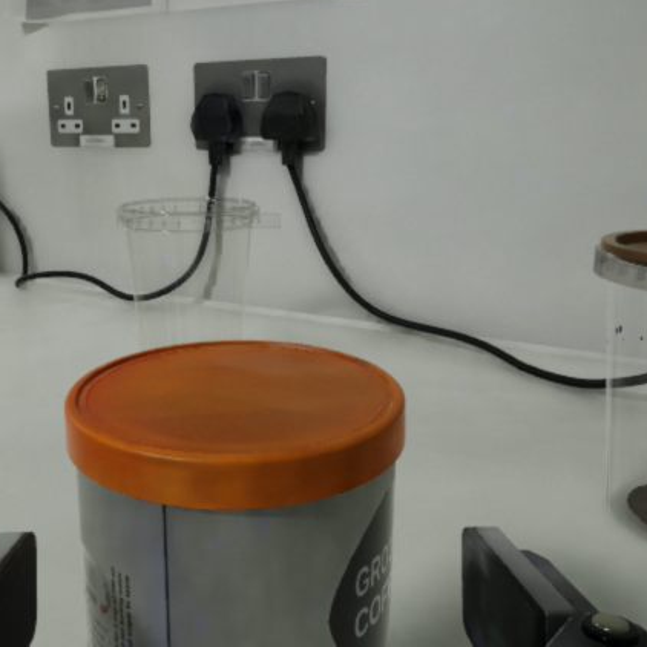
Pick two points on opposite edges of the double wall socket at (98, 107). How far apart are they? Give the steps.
Physical size ≈ 8.5 cm
Opposite edges: (97, 67), (100, 147)
Size in the image = sqrt((100 - 97)^2 + (147 - 67)^2) = 80 px
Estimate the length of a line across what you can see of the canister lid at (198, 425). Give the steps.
Physical size ≈ 6.9 cm
Opposite edges: (64, 425), (406, 425)
Size in the image = 406 - 64 = 342 px
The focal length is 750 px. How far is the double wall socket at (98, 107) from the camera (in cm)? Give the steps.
Distance = focal length * physical size / size in the image = 750 * 8.5 / 80 = 79.7 cm
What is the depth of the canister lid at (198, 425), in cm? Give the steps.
Distance = focal length * physical size / size in the image = 750 * 6.9 / 342 = 15.1 cm
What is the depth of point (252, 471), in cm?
13.4
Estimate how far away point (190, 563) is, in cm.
14.0
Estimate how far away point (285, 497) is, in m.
0.136
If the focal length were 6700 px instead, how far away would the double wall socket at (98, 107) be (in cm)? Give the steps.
Distance = focal length * physical size / size in the image = 6700 * 8.5 / 80 = 711.9 cm
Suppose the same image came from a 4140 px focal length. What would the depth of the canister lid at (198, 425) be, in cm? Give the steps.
Distance = focal length * physical size / size in the image = 4140 * 6.9 / 342 = 83.5 cm
